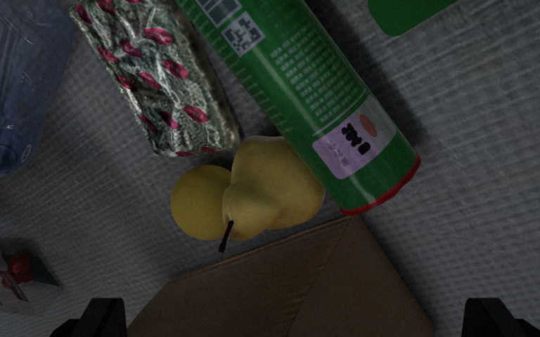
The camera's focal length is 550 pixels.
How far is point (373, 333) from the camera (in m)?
0.423
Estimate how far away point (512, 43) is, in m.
0.330
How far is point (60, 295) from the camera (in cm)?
79.0
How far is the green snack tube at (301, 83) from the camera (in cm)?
35.0
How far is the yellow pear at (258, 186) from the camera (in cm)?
41.4
